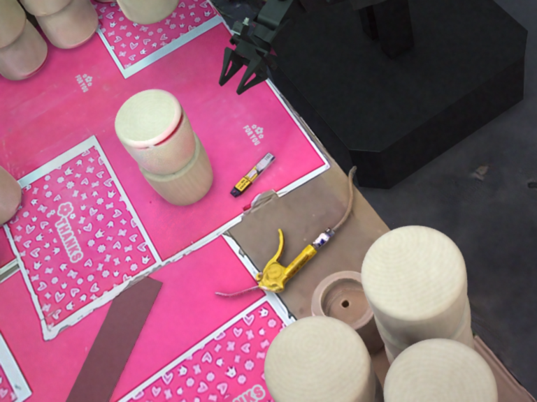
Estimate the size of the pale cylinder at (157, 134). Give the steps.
Actual span ≈ 17.8 cm
Opposite edges: (132, 96), (181, 169)
Span in the image = √((181 - 132)² + (169 - 96)²) = 88 px
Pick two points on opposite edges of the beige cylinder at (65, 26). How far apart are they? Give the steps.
Actual span ≈ 14.0 cm
Opposite edges: (45, 35), (97, 13)
Span in the image = √((97 - 45)² + (35 - 13)²) = 56 px
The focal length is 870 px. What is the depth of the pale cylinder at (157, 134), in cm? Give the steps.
Distance from the camera = focal length × actual span / span in the image = 870 × 17.8 / 88 = 176.0 cm
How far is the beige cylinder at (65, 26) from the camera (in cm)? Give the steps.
Distance from the camera = focal length × actual span / span in the image = 870 × 14.0 / 56 = 217.5 cm
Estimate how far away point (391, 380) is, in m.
1.090
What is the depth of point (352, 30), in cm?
256.9
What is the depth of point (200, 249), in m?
1.856
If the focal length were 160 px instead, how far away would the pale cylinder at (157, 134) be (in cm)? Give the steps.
Distance from the camera = focal length × actual span / span in the image = 160 × 17.8 / 88 = 32.4 cm
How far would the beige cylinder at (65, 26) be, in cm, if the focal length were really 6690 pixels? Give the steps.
Distance from the camera = focal length × actual span / span in the image = 6690 × 14.0 / 56 = 1672.5 cm
